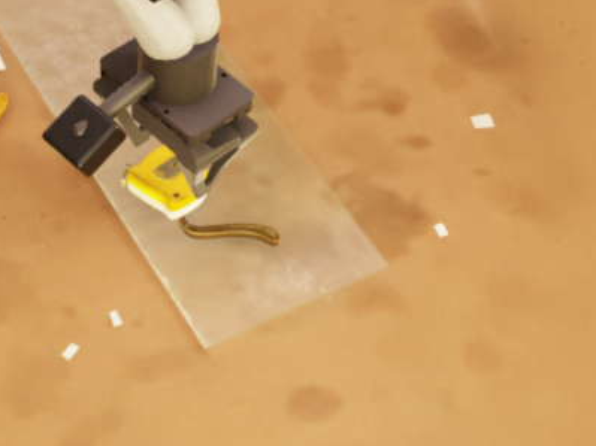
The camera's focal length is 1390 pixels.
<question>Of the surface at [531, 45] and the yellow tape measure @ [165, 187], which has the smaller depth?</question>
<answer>In this photo, of the surface at [531, 45] and the yellow tape measure @ [165, 187], the one closer to the camera is the yellow tape measure @ [165, 187].</answer>
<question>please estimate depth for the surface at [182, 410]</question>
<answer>The surface at [182, 410] is at a depth of 101 centimetres.</answer>
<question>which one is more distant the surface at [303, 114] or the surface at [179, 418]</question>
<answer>Between the surface at [303, 114] and the surface at [179, 418], the more distant from the lens is the surface at [303, 114].</answer>
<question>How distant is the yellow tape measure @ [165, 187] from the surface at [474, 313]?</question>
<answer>From the surface at [474, 313] to the yellow tape measure @ [165, 187] it is 26 centimetres.</answer>
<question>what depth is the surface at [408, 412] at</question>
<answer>The distance from the camera to the surface at [408, 412] comes out to 102 centimetres.</answer>
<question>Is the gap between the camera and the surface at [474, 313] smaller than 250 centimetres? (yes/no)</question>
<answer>yes</answer>
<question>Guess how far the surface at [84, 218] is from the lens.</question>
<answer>The distance from the camera to the surface at [84, 218] is 110 centimetres.</answer>
